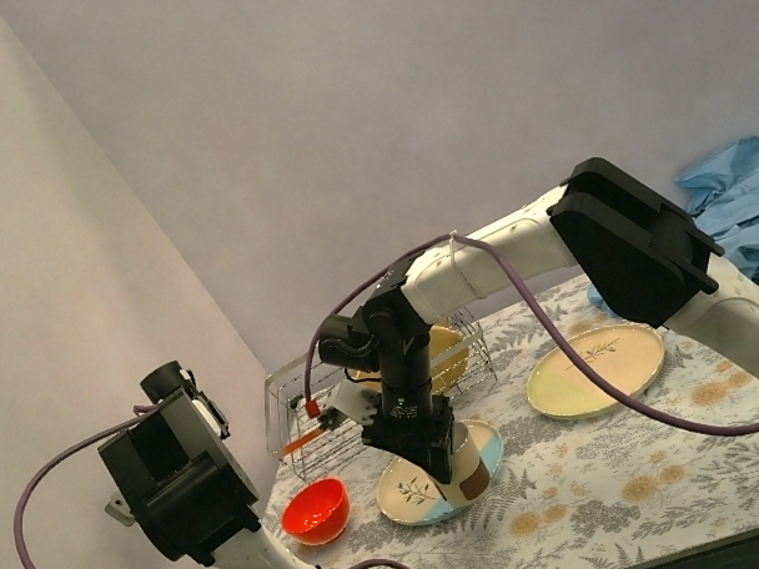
**So how far is the red bowl @ [316, 508] from the metal wire dish rack @ [302, 441]?
A. 0.07 m
B. 0.11 m**
B

**I'm curious how wide the red bowl @ [316, 508] is.
A. 0.10 m
B. 0.22 m**
A

**what depth is the metal wire dish rack @ [302, 441] at
A. 1.21 m
B. 0.57 m**
A

